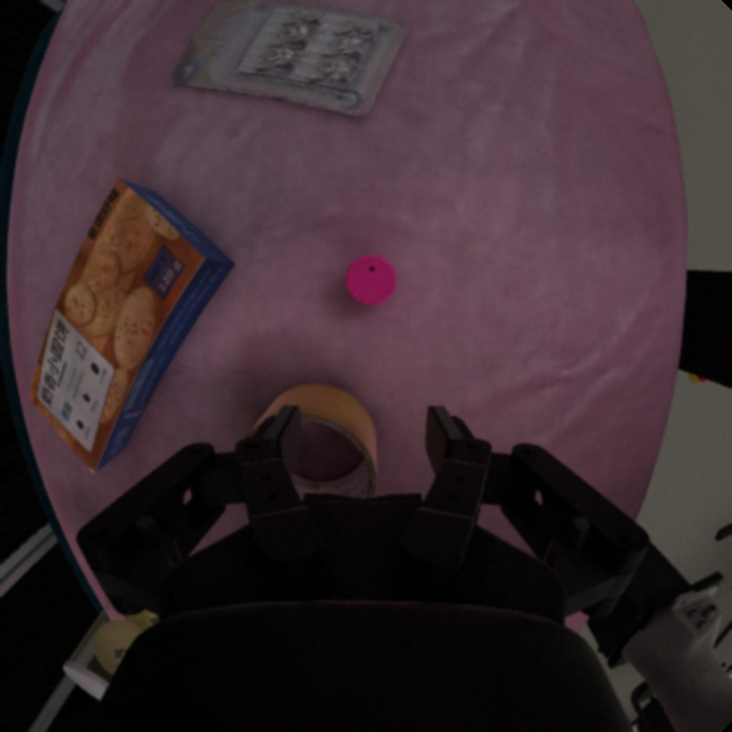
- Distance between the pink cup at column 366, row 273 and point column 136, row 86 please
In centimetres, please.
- 27.7 centimetres
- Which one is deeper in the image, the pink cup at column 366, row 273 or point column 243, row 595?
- the pink cup at column 366, row 273
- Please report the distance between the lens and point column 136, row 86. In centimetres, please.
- 18.9 centimetres
